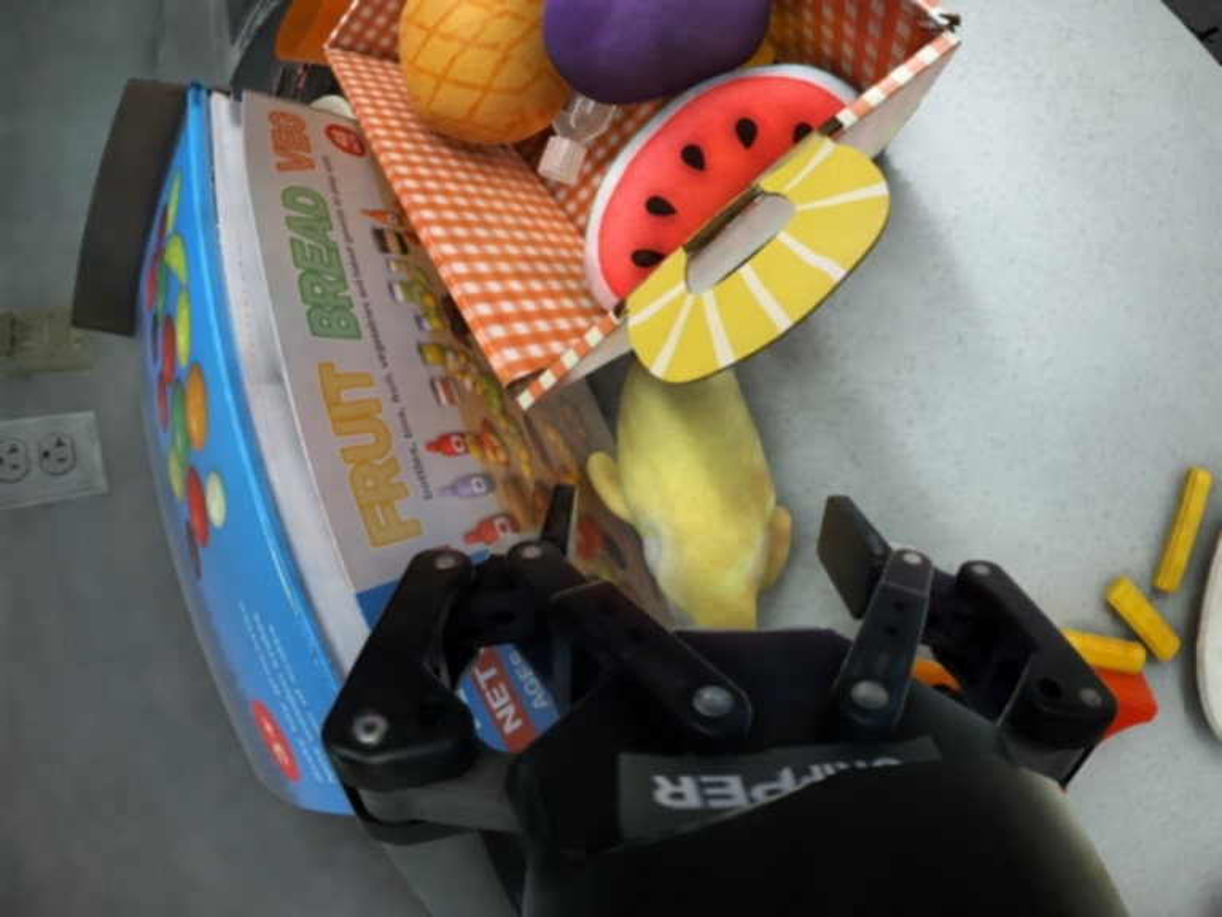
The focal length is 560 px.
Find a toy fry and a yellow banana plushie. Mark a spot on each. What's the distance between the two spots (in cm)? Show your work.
Toy fry: at (1160, 640), depth ≈ 14.3 cm
Yellow banana plushie: at (704, 572), depth ≈ 19.7 cm
Offset across the image ≈ 19.9 cm
Depth offset = 19.7 - 14.3 = 5.4 cm
Straight-line distance = √(offset across the image² + depth offset²) = √(19.9² + 5.4²) = 20.6 cm
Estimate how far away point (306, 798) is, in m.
0.157
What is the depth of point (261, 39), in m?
0.419
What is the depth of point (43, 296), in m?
0.279
